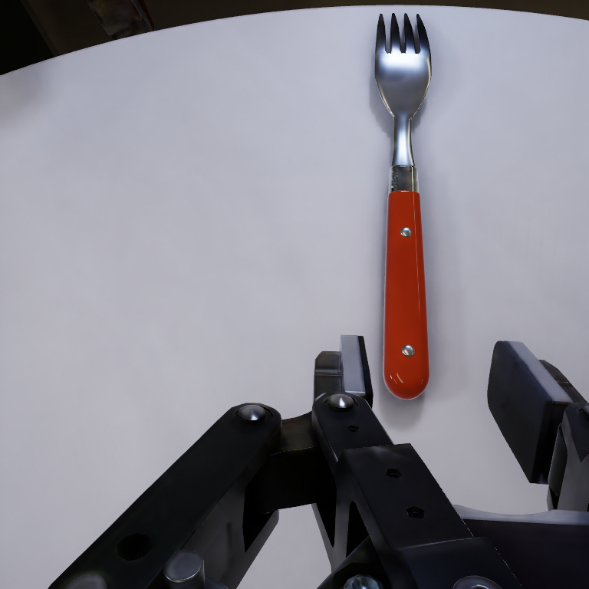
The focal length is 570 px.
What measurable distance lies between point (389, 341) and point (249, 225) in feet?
0.265

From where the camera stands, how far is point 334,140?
0.867 ft

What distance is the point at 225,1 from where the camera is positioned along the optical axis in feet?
4.120

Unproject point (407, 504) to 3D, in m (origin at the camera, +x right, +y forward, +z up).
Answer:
(0.017, 0.084, -0.031)

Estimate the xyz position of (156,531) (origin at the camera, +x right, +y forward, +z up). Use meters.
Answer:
(-0.020, 0.084, -0.035)

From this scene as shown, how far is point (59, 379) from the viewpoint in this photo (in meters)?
0.231

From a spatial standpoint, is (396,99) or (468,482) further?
(396,99)

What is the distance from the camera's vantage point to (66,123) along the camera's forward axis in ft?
0.894

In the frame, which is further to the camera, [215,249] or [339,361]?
[215,249]

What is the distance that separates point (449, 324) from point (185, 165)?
137 millimetres

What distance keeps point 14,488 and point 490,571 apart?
0.662ft

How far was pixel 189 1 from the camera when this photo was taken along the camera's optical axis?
125.9 centimetres

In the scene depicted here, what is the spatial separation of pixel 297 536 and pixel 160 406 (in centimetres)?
7.2

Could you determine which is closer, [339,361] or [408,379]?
[339,361]

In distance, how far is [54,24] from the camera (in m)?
1.249

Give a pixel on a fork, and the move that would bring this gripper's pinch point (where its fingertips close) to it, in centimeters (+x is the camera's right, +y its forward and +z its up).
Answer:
(405, 237), offset (0.8, 6.8, 4.4)

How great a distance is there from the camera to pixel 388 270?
9.10 inches

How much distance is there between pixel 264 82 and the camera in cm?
27.7
